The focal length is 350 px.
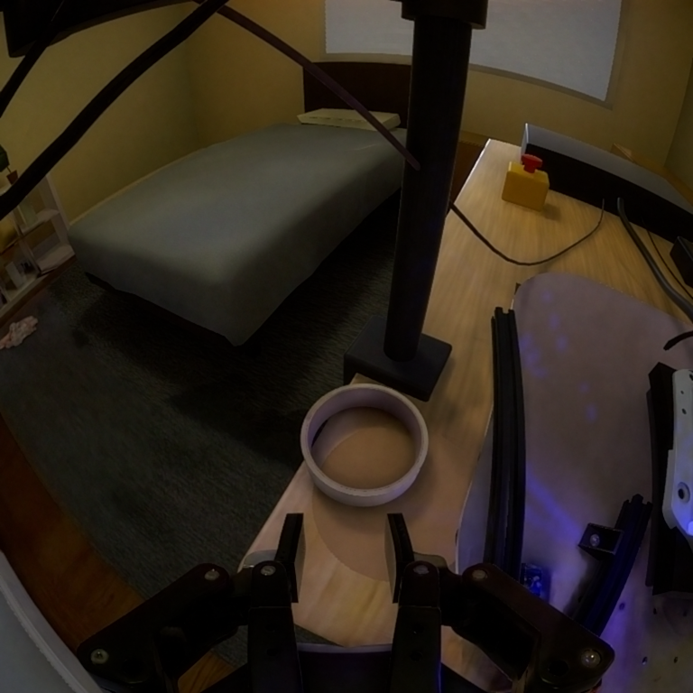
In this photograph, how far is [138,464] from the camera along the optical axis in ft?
3.37

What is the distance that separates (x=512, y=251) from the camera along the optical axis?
42.7cm

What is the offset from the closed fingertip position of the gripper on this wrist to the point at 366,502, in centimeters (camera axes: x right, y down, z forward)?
(1.3, 1.6, 6.6)

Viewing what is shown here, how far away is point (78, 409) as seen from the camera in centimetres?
116.1

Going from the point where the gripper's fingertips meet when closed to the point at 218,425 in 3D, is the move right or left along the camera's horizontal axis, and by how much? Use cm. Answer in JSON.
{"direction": "left", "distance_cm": 45.3}

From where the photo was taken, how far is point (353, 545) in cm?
19.7

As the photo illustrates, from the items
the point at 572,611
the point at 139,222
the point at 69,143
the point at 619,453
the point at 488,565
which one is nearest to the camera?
the point at 69,143

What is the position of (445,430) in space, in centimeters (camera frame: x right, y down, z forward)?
(7.6, 6.5, 25.3)

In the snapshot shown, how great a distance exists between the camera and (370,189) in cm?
153.2

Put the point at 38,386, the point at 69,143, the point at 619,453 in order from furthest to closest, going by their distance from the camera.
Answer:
the point at 38,386, the point at 619,453, the point at 69,143

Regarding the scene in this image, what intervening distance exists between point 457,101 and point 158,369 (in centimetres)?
147.1

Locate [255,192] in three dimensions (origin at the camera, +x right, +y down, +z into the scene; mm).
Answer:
(-347, -589, 1206)

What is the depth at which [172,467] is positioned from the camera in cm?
103.0

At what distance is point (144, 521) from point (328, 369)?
2.853ft

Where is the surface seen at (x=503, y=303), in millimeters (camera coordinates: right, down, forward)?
(173, -47, 352)

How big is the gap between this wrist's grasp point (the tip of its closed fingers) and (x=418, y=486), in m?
0.10

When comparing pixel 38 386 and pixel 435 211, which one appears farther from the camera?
pixel 38 386

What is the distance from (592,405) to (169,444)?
1.23 meters

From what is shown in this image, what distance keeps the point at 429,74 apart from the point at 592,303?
35.2 cm

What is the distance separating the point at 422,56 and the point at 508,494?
0.25 m

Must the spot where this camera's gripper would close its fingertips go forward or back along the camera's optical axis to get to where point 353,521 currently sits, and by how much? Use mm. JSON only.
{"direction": "forward", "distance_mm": 68}

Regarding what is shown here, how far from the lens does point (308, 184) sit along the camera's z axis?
1242mm

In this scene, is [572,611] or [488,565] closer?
[488,565]

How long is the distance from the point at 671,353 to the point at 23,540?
184.0 centimetres

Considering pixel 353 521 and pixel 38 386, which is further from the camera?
pixel 38 386

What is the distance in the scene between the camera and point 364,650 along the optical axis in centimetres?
6.5

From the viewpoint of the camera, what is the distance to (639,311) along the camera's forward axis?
0.34 meters
